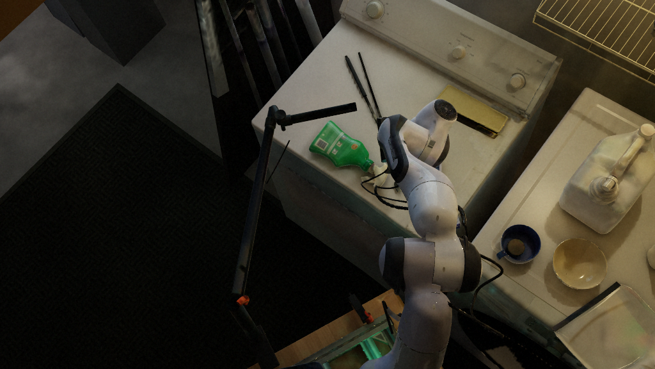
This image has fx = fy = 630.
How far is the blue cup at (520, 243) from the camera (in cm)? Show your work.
Physical span ≈ 10.8 cm
Opposite edges: (500, 240), (540, 247)
Span in the image = √((540 − 500)² + (247 − 240)²) = 41 px
Depth = focal length × physical span / span in the image = 630 × 10.8 / 41 = 166.0 cm
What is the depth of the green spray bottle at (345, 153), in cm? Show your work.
Physical span ≈ 20.1 cm
Opposite edges: (318, 133), (368, 170)
Span in the image = √((368 − 318)² + (170 − 133)²) = 62 px
Depth = focal length × physical span / span in the image = 630 × 20.1 / 62 = 204.2 cm
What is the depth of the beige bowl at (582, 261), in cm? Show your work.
Physical span ≈ 13.8 cm
Opposite edges: (579, 238), (579, 289)
Span in the image = 289 − 238 = 51 px
Depth = focal length × physical span / span in the image = 630 × 13.8 / 51 = 170.5 cm
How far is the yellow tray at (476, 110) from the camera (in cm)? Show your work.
Physical span ≈ 23.4 cm
Opposite edges: (441, 91), (503, 126)
Span in the image = √((503 − 441)² + (126 − 91)²) = 71 px
Depth = focal length × physical span / span in the image = 630 × 23.4 / 71 = 207.6 cm
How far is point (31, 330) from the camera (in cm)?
288.9
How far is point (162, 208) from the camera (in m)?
3.067
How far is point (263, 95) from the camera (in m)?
2.810
